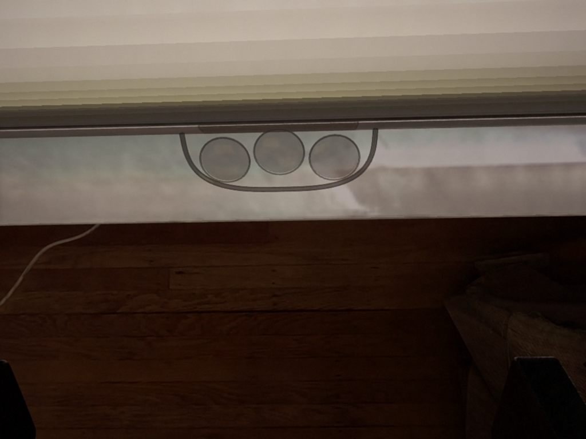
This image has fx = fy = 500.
The arm's lateral step to align the jaws with pixel <3, 214> is 8.2 inches to the left.
The distance separating pixel <398, 160> from the fingertips is 10.9 inches.
The left/right gap between the gripper fingers and pixel <57, 115> measures 2.2 inches to the left.
Relative to the camera, pixel <57, 115> sits at a depth of 5.1 inches.
